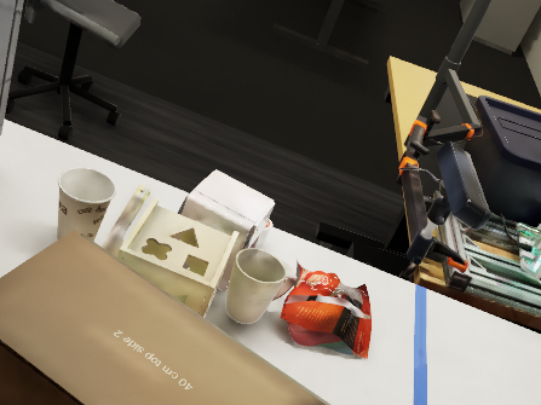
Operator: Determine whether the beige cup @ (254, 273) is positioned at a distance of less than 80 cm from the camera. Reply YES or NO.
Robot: NO
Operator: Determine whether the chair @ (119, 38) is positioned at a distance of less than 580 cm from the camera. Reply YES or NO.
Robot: YES
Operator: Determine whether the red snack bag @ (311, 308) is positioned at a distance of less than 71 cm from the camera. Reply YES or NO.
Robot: NO
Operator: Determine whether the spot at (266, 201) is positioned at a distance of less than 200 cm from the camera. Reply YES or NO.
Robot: YES
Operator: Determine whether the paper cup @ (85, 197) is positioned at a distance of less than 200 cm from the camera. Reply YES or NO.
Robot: YES
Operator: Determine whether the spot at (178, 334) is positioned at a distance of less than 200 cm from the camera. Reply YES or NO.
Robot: YES
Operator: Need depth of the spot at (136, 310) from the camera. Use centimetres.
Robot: 89.7 cm
